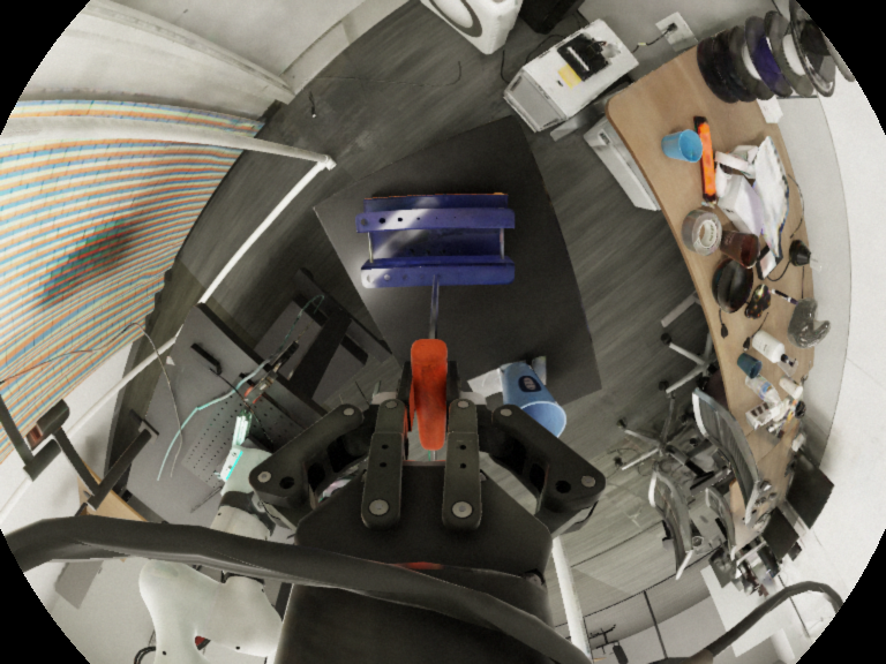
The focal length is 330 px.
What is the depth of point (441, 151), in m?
0.411
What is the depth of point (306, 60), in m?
1.026
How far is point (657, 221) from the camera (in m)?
1.350
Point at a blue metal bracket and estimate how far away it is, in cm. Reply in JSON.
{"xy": [453, 254], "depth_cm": 47.2}
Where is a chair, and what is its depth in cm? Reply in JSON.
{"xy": [671, 472], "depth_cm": 145.2}
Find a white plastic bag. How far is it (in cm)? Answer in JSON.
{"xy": [772, 170], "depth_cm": 50.2}
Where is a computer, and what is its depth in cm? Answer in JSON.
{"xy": [531, 93], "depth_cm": 93.5}
